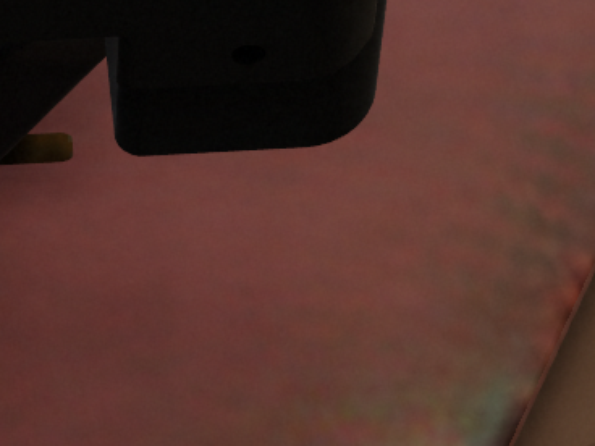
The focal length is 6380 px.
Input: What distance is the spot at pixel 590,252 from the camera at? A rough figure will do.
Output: about 57 centimeters
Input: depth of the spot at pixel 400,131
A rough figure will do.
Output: about 58 centimeters
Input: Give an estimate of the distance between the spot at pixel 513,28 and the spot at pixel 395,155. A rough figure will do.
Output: about 2 centimeters
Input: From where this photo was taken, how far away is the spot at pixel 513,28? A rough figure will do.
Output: about 58 centimeters
